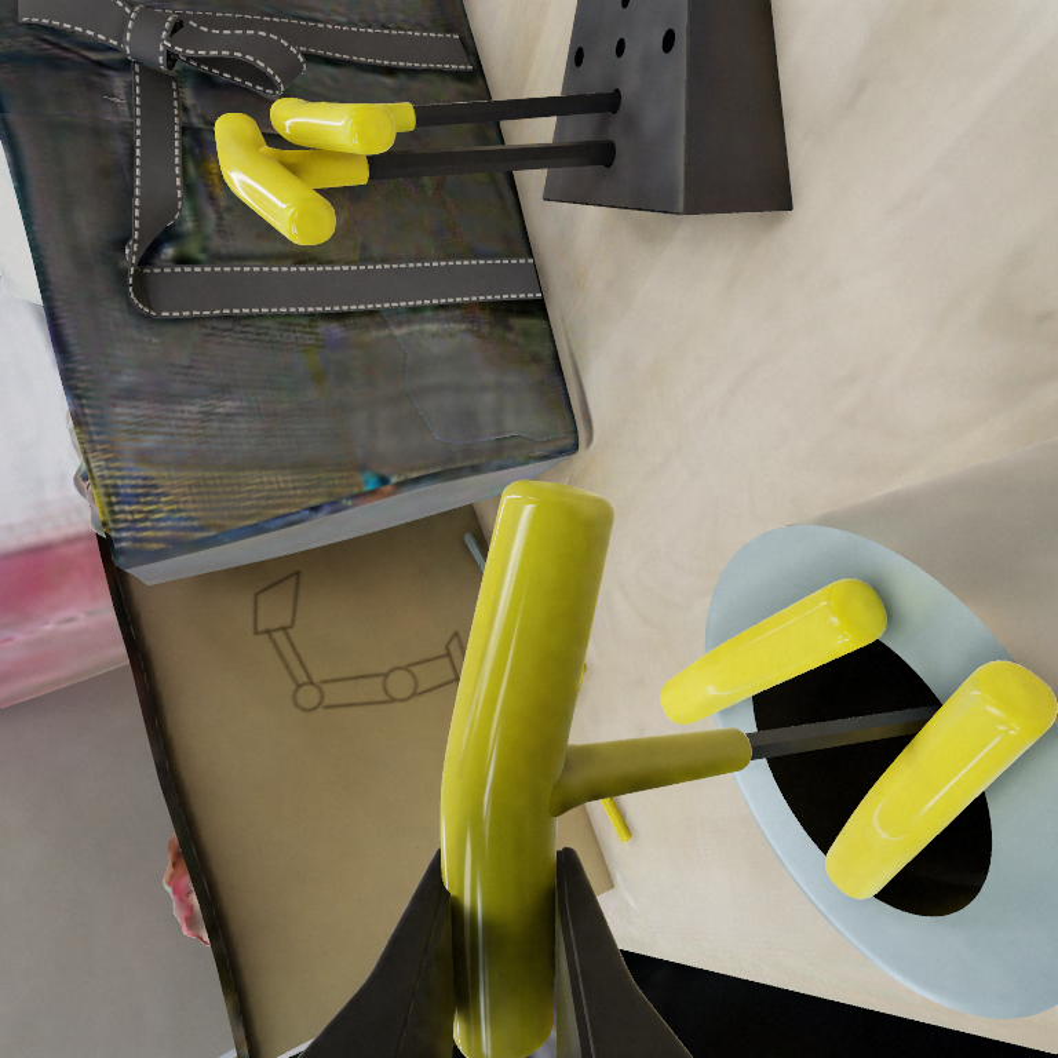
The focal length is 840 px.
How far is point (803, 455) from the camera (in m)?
0.389
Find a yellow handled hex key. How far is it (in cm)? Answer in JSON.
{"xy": [814, 627], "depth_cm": 15.1}
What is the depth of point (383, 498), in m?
0.554
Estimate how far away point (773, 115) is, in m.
0.346
